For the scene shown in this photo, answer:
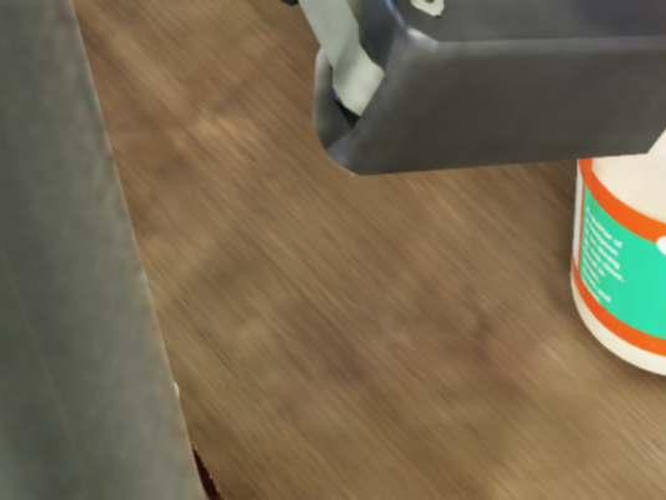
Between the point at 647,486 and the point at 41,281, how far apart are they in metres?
0.266

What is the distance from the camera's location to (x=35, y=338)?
141 mm

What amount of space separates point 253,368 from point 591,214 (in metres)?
0.087

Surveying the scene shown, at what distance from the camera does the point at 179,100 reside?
1.500 ft

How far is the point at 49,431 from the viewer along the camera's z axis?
0.151m

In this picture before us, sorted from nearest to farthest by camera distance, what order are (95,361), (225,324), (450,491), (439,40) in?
1. (95,361)
2. (439,40)
3. (450,491)
4. (225,324)

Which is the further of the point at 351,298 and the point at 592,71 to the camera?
the point at 351,298

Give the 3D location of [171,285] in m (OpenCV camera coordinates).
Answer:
(-0.038, 0.008, 0.423)

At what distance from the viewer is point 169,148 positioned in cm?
44.8

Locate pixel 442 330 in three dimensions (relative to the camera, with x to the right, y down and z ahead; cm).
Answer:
(2.5, 1.8, 41.0)

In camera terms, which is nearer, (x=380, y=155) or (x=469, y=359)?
(x=380, y=155)

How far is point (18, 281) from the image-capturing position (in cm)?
13.6

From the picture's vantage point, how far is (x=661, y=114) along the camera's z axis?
26.6cm

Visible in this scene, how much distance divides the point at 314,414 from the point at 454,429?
0.031 metres

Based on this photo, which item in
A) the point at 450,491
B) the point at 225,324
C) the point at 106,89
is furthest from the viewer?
the point at 106,89

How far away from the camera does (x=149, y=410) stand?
0.163 m

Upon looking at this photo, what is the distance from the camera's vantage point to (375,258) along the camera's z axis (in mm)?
424

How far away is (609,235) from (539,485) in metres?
0.057

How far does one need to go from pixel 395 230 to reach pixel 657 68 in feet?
0.581

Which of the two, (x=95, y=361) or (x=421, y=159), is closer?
(x=95, y=361)

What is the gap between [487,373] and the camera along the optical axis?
403 mm

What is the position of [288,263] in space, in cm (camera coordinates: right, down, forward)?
(-1.1, 0.3, 42.5)
